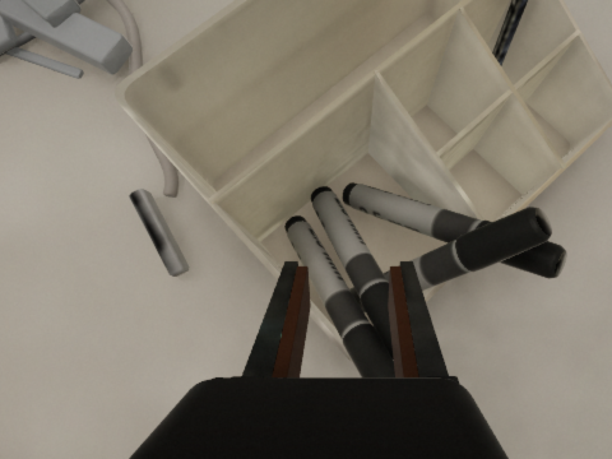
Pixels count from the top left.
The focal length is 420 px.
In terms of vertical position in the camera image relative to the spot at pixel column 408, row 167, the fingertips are further down.
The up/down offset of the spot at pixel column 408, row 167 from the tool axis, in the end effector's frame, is 0.016 m down.
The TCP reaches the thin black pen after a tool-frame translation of 0.096 m right, 0.060 m up and 0.184 m forward.
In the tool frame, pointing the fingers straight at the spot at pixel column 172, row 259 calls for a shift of 0.117 m left and 0.073 m down.
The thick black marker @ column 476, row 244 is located 0.094 m from the end effector's fingertips.
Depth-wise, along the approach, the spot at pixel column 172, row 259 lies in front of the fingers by 0.131 m.
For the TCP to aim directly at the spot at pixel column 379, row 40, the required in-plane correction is 0.019 m right and 0.050 m up.
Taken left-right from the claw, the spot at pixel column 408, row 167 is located 0.034 m right.
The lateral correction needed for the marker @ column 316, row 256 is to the left.
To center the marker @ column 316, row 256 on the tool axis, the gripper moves 0.021 m left and 0.058 m down.
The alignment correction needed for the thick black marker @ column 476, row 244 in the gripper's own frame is 0.058 m right and 0.026 m down.
